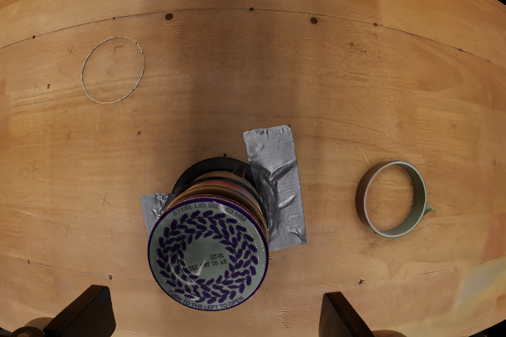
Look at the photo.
The alignment correction needed for point (139,107) in the tool frame is 3.7 inches to the left and 4.4 inches up.
The range from the camera to the tape roll seen at (415,213) is 10.1 inches.
Between point (112,21) and point (56,170), the end-of-arm tool is nearest to point (56,170).
Depth-wise, along the approach, point (139,107) lies in front of the fingers by 6.5 inches.
Measured sideways from the fingers, the position of the tape roll seen at (415,213) is 8.2 inches to the right.
